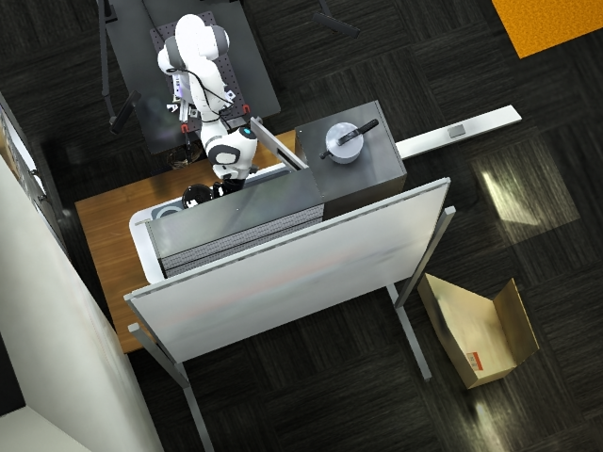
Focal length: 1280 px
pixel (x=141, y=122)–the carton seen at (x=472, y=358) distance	5.3 feet
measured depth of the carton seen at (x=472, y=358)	16.9 feet
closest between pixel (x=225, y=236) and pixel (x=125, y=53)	pixel (x=225, y=236)
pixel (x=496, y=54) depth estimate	19.0 feet
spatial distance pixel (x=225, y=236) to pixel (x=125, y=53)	3.5 feet
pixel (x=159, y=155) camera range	18.5 feet
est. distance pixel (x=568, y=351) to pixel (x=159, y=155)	6.4 feet
